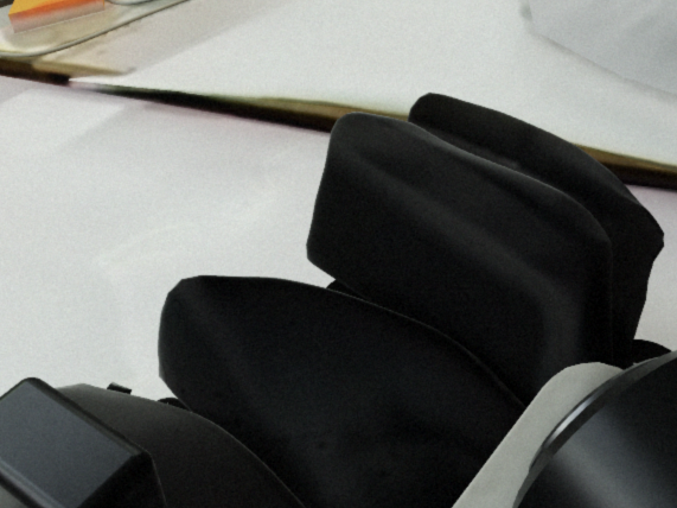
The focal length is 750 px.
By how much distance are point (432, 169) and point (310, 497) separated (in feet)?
0.49

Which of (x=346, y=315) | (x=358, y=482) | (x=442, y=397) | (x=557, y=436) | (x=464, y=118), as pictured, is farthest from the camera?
(x=464, y=118)

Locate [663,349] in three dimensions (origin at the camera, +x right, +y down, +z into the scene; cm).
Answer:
(14.2, 4.2, 33.2)

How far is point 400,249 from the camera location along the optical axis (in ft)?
1.13

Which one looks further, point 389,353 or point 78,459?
point 389,353

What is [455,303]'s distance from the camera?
32.5 cm

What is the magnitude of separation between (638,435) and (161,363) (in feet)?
0.83

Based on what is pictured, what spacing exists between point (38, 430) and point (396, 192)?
21.7cm

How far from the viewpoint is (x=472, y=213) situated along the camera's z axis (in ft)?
1.05

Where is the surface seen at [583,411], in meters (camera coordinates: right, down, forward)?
(0.040, 0.026, 0.124)

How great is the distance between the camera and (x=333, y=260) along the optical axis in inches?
14.97

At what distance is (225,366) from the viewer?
0.31 meters

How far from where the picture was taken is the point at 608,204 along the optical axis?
0.33 meters

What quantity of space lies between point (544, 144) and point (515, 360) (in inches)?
4.47

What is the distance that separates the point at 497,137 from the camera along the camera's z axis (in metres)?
0.37

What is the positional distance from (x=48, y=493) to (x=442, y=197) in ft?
0.72

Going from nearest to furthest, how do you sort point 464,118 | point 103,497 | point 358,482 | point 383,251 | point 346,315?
1. point 103,497
2. point 358,482
3. point 346,315
4. point 383,251
5. point 464,118

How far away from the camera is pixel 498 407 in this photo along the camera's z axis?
0.955ft

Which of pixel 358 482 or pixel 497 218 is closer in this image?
pixel 358 482

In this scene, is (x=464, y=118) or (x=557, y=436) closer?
(x=557, y=436)

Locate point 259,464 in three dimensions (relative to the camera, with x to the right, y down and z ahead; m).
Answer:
(-0.029, 0.077, 0.275)

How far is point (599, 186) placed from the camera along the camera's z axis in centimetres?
33.6
